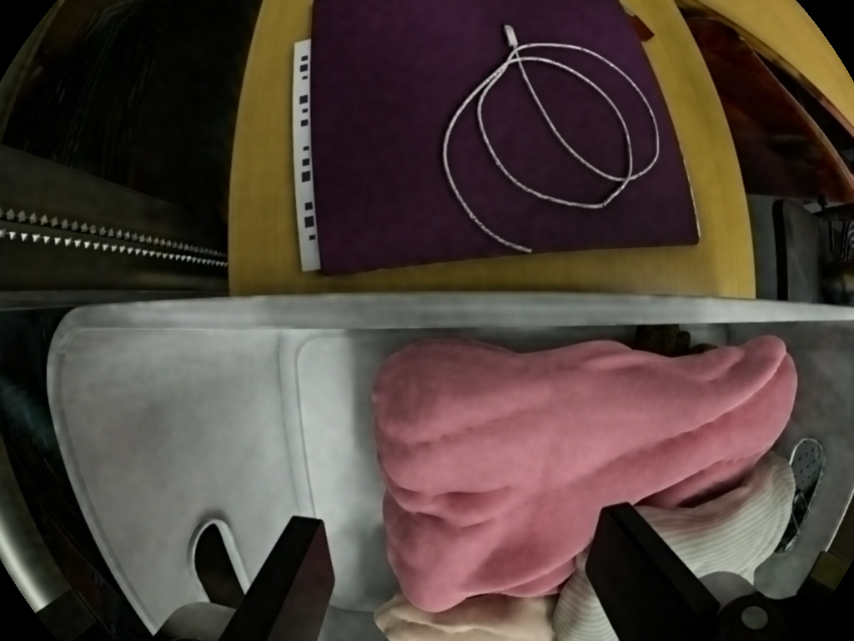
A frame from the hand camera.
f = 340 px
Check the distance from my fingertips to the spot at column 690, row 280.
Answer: Estimated at 266 millimeters.
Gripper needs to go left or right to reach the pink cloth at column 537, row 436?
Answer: Looks like right.
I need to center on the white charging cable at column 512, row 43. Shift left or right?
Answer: I'm going with right.
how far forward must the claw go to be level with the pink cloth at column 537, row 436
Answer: It's 52 millimeters.
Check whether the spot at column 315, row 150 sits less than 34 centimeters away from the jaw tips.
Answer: yes
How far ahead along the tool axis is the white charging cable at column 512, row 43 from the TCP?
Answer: Roughly 135 millimeters ahead of the tips.
